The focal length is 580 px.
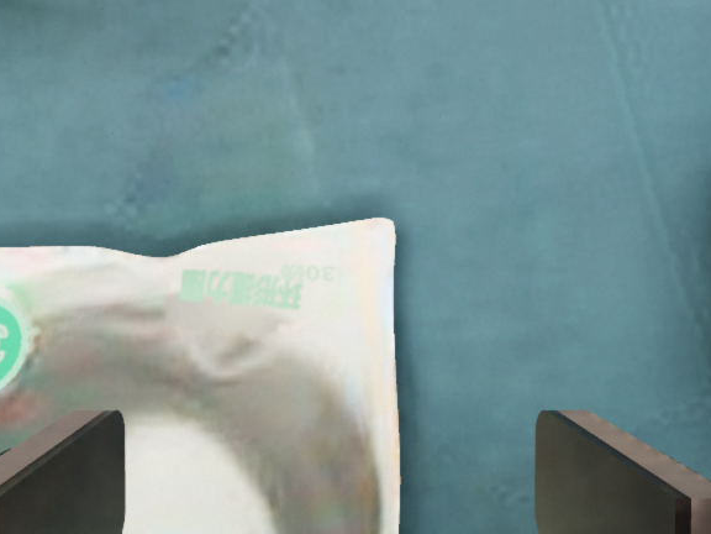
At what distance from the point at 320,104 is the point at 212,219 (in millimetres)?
55

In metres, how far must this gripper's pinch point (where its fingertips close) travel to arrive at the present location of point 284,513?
0.100

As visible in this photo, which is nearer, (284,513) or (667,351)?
(284,513)

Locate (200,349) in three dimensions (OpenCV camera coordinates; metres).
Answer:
(-0.049, 0.026, 0.181)

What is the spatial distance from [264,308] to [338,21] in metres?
0.102

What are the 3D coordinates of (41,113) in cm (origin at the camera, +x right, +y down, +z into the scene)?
(-11.1, -5.4, 19.9)

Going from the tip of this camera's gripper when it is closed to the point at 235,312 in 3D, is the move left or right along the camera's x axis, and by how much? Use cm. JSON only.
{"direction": "left", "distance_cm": 3.4}

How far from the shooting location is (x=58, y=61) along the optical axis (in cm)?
19.8

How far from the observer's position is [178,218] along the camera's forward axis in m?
0.201

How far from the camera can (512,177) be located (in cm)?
20.4

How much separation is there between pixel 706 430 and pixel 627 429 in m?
0.027

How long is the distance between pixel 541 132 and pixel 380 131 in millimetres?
55

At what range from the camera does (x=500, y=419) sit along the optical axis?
8.09 inches

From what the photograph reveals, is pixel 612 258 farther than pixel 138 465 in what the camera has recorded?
Yes

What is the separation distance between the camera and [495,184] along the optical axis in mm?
204

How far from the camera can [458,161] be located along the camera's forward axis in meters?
0.203

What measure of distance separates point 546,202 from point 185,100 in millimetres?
130

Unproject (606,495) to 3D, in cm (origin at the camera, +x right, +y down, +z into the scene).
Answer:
(3.1, 2.8, 7.5)

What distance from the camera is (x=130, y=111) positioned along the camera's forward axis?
0.200m

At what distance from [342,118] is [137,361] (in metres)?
0.106

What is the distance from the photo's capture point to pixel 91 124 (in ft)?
0.653

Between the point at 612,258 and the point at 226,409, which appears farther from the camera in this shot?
the point at 612,258

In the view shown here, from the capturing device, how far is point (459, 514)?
0.206 meters

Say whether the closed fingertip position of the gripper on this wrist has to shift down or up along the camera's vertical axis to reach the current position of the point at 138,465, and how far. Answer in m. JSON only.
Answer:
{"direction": "down", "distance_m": 0.030}

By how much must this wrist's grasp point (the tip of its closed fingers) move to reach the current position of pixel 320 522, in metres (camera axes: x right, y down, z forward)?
(-0.007, 0.047, 0.087)
